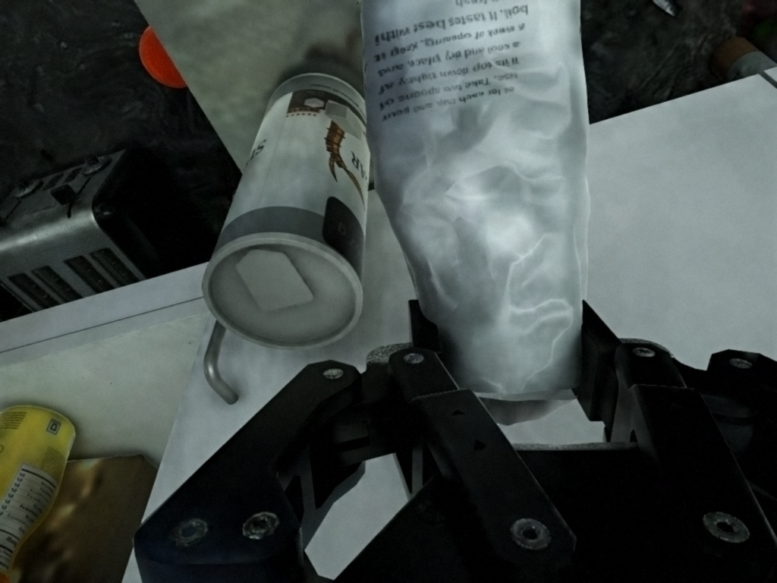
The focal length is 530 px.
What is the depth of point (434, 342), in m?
0.135
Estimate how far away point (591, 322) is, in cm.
14.4
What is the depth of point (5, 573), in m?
0.430
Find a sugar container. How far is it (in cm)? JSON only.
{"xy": [302, 219], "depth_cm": 24.6}
